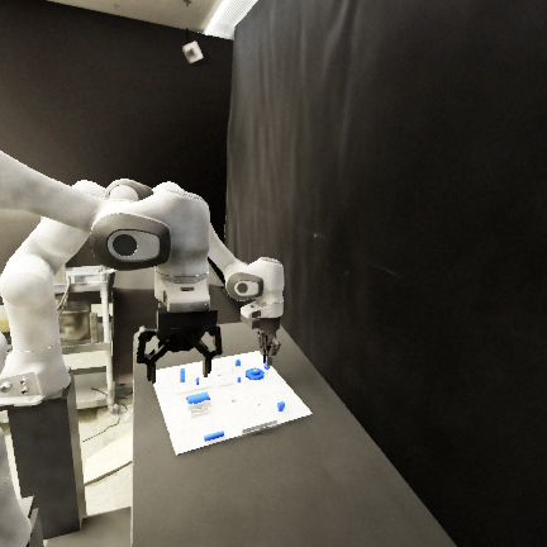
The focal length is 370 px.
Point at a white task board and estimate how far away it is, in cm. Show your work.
Position in the image: (236, 403)
Edge pixels: (163, 414), (282, 378)
Apparent size = √((282 - 163)² + (414 - 378)²) = 124 px
Actual size ≈ 38.1 cm
Distance = focal length · actual size / apparent size = 370 · 38.1 / 124 = 113.7 cm
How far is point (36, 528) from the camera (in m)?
0.710
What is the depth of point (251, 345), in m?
1.437
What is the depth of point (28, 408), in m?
1.015
